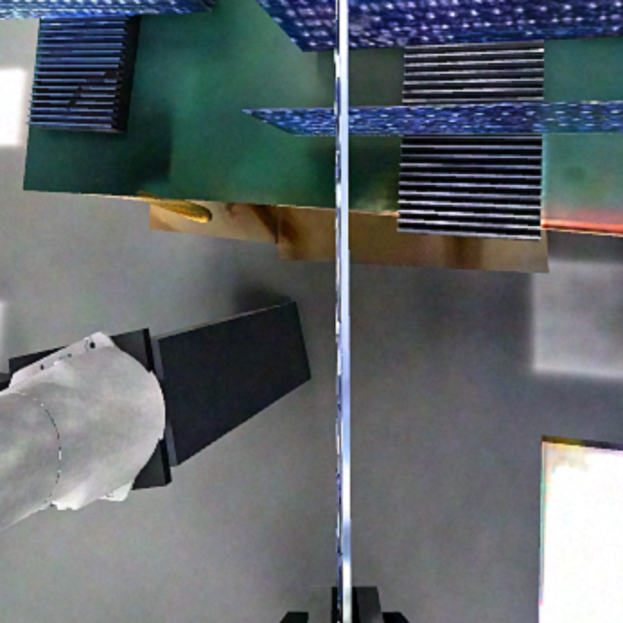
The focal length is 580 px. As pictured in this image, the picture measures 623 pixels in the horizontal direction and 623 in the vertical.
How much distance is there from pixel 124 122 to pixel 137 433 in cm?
35.8

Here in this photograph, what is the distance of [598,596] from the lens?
0.344 meters

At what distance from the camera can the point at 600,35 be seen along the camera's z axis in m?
0.475

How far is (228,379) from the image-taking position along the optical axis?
849 millimetres

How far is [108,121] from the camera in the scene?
2.204 feet

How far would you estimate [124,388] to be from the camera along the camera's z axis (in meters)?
0.672

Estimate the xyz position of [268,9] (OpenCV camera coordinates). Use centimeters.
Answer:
(-4.0, -28.3, 48.1)

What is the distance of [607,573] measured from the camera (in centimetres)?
34.1

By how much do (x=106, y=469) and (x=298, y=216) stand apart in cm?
40.1

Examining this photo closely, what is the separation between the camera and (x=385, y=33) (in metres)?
0.511

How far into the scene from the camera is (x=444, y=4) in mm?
441

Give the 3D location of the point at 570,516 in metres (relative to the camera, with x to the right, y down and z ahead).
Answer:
(0.138, 0.098, 0.343)

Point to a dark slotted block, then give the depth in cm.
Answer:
(81,61), 67.4 cm
